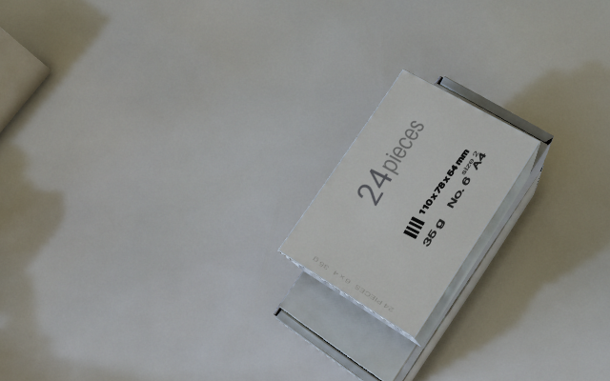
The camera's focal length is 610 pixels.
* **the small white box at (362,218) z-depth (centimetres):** 29.0
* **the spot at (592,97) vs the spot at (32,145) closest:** spot at (592,97)
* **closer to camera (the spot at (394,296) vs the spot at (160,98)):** spot at (394,296)
